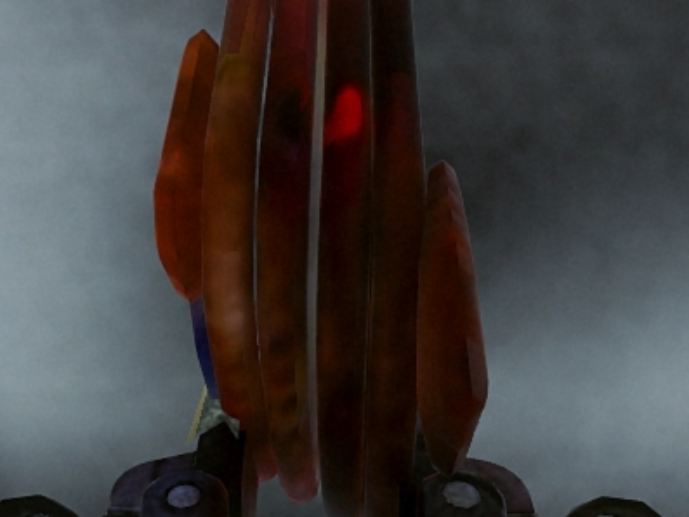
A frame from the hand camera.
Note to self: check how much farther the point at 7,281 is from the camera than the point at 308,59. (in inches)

7.4 inches

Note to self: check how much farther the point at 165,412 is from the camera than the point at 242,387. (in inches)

9.1 inches

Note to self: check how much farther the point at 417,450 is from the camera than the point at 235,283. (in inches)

0.8 inches

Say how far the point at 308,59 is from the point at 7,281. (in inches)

8.7 inches

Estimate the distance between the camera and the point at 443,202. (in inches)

4.6 inches

